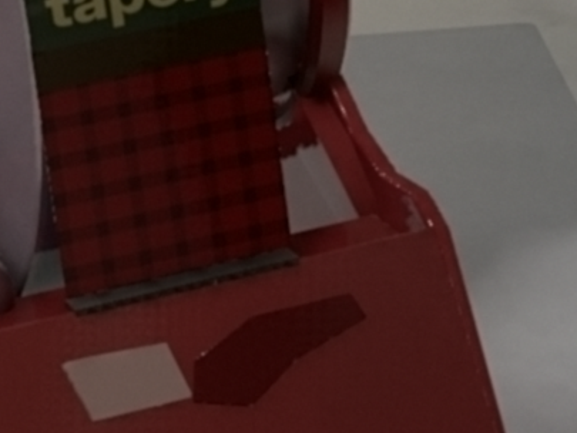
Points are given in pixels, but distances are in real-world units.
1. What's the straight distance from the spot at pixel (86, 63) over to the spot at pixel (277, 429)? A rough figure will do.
~4 cm
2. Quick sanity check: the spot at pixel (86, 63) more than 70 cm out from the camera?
no
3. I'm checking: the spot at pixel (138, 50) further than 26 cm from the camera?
yes
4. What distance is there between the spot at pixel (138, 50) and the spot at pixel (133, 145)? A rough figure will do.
~1 cm
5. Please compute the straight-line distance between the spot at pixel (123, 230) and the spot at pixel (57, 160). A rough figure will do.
~1 cm
